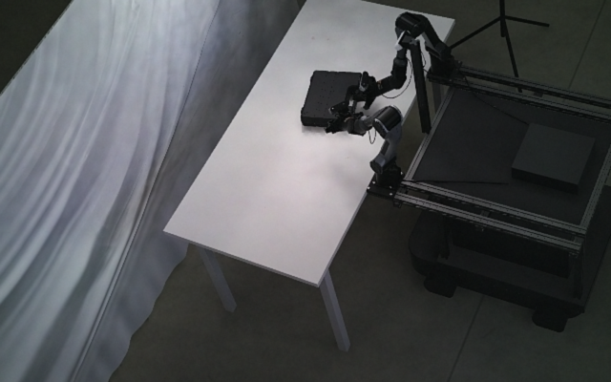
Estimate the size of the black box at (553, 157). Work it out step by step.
True size ≈ 26.6 cm
Endpoints: (519, 148), (588, 167)
Size in pixels = √((588 − 519)² + (167 − 148)²) = 72 px
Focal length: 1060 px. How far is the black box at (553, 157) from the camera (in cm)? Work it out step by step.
Depth = focal length × true size / size in pixels = 1060 × 26.6 / 72 = 391.6 cm
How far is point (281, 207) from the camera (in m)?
4.163
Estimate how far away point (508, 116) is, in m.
4.266
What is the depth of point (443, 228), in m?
4.305
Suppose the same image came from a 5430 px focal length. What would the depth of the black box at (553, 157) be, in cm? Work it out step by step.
Depth = focal length × true size / size in pixels = 5430 × 26.6 / 72 = 2006.1 cm
